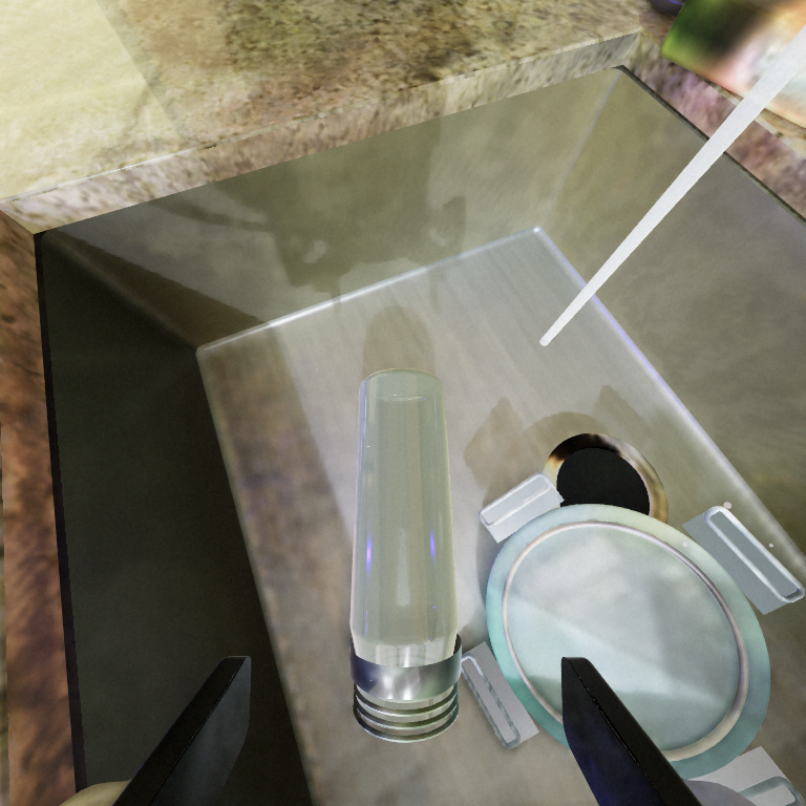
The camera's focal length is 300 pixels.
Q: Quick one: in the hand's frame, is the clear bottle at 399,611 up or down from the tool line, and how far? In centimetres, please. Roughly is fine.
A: 3 cm down
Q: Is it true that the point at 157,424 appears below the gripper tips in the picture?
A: no
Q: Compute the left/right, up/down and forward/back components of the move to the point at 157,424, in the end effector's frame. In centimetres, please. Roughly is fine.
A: 16 cm left; 7 cm up; 9 cm forward
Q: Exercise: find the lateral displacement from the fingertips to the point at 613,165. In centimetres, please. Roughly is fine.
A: 17 cm right
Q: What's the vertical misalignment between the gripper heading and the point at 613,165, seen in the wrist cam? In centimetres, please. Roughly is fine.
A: 28 cm up
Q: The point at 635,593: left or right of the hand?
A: right
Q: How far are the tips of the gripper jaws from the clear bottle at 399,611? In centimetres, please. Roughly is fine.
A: roughly 8 cm
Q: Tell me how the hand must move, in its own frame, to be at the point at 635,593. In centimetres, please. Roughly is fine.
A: 14 cm right; 3 cm down; 9 cm forward
